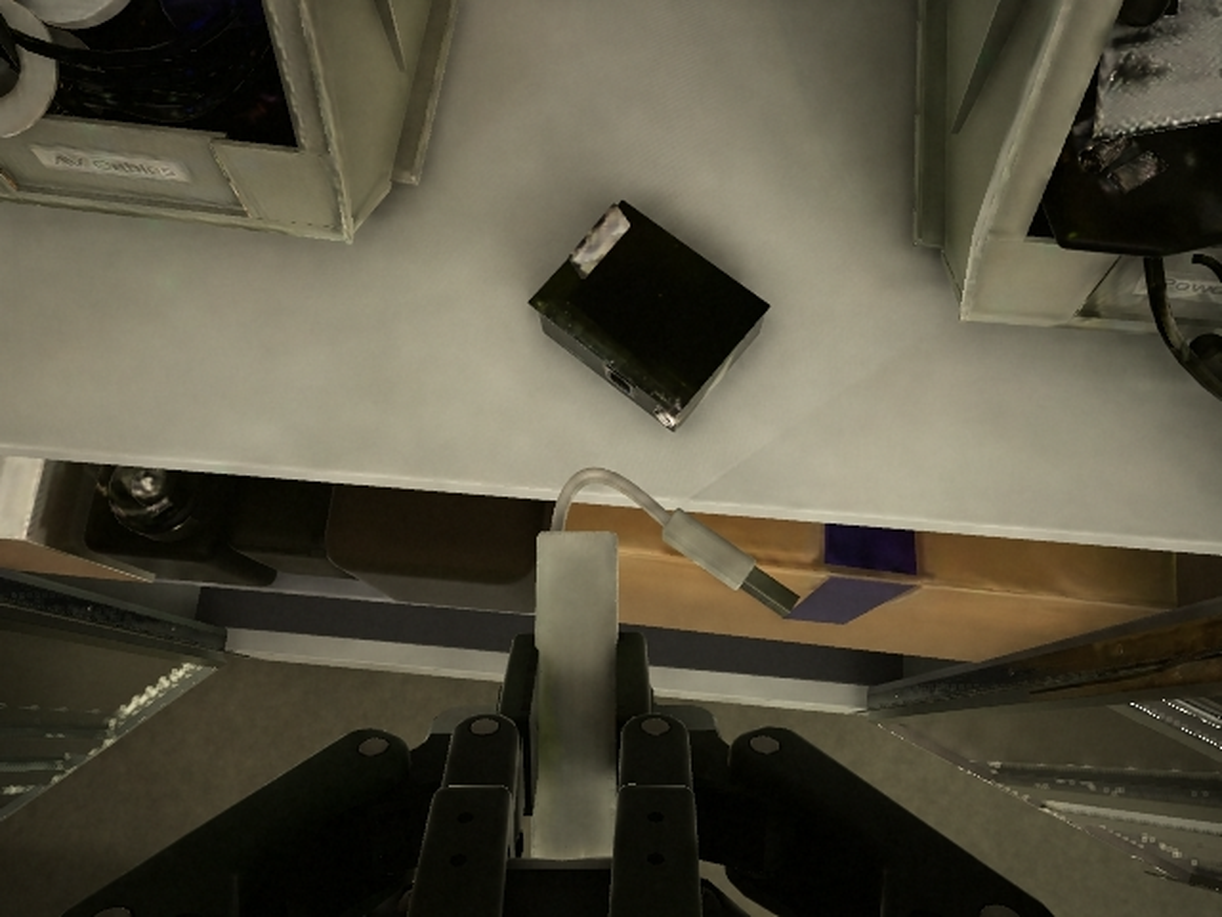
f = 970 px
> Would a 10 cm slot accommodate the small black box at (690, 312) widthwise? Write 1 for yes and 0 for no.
1
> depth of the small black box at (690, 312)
Approx. 39.8 cm.
